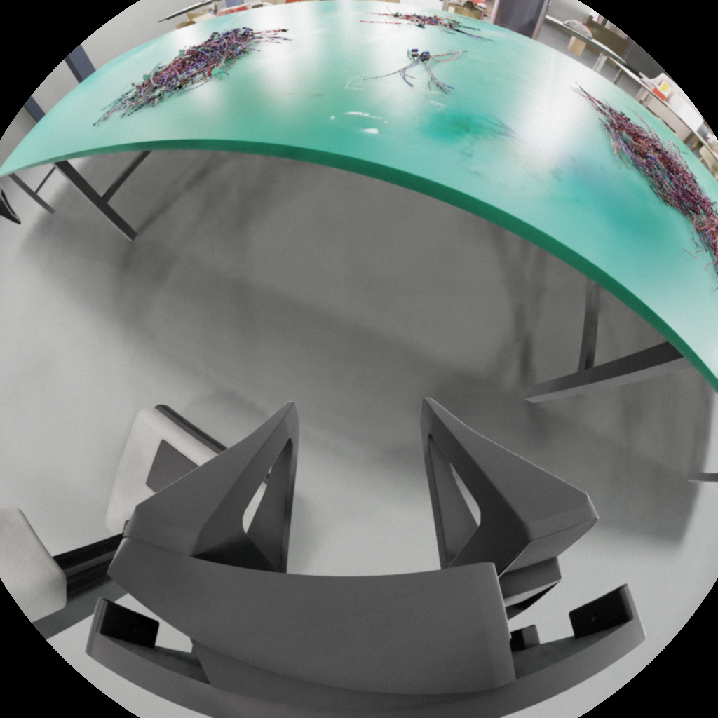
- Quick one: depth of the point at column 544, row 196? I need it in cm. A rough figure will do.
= 21
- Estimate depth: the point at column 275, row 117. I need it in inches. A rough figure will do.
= 9
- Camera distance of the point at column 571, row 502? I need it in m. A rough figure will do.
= 0.04
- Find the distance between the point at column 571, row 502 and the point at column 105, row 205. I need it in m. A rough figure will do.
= 1.48
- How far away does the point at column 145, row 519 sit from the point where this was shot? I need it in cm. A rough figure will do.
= 4
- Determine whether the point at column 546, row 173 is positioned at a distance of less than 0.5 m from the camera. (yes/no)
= Yes.
